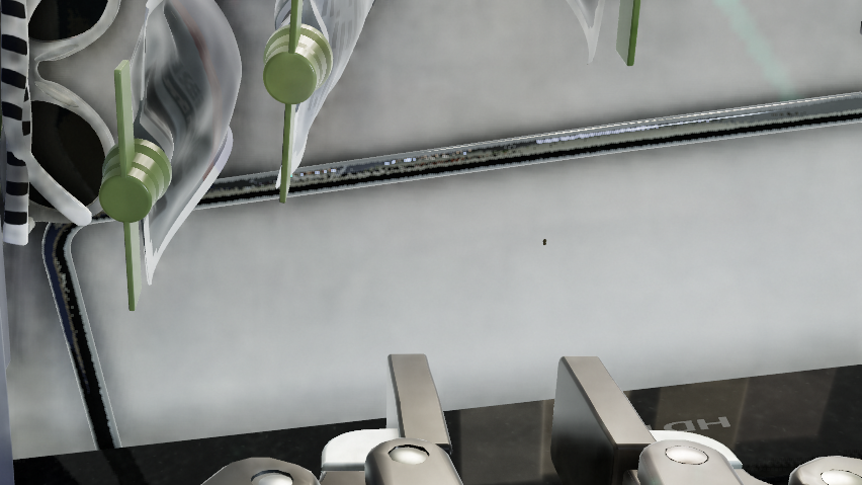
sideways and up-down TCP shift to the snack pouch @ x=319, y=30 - 33 mm left and 63 mm up
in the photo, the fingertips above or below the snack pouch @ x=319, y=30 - below
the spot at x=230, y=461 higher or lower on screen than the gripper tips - lower
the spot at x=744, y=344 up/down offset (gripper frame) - 79 mm down
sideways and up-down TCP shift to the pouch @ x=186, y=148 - 73 mm left and 28 mm up
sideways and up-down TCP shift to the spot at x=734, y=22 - 117 mm right and 61 mm up
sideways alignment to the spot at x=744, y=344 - 154 mm right
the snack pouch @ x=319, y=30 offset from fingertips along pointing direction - 87 mm
